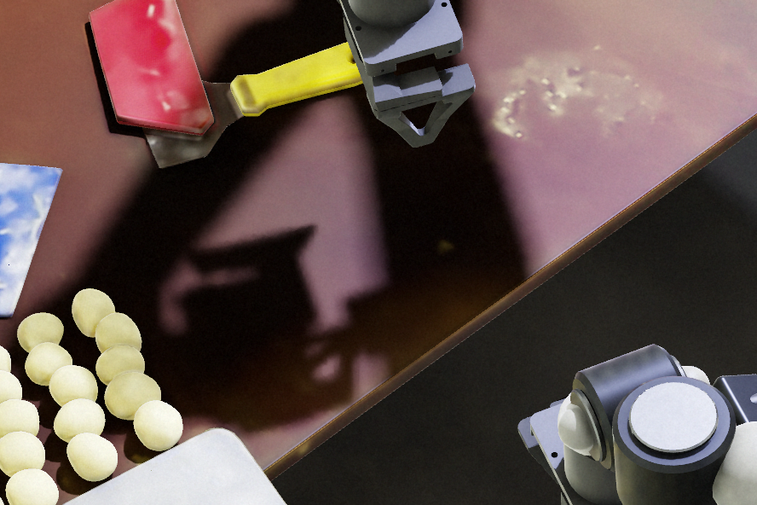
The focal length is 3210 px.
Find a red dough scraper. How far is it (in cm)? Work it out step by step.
Position in the image: (161, 84)
Edge pixels: (105, 82), (193, 57)
Size in pixels = √((193 - 105)² + (82 - 57)²) = 91 px
Real size ≈ 6.7 cm
Distance from the camera = focal length · real size / size in pixels = 3210 · 6.7 / 91 = 236.3 cm
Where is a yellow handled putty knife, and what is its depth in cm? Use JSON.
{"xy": [332, 60], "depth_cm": 231.0}
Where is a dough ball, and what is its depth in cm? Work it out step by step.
Position in the image: (72, 383)
Edge pixels: (49, 388), (96, 381)
Size in pixels = √((96 - 49)² + (388 - 381)²) = 48 px
Real size ≈ 3.2 cm
Distance from the camera = focal length · real size / size in pixels = 3210 · 3.2 / 48 = 214.0 cm
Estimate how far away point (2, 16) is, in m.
2.364
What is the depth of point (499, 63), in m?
2.321
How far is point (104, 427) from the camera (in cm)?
215.2
